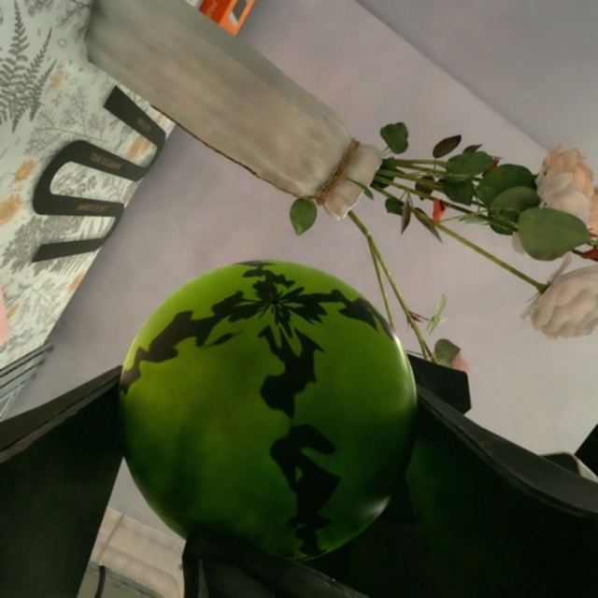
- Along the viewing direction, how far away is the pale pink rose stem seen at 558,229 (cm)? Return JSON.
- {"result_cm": 30.8}
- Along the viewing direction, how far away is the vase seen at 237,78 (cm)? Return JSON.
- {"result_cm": 34.7}
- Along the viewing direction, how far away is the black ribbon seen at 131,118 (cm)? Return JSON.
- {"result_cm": 51.5}
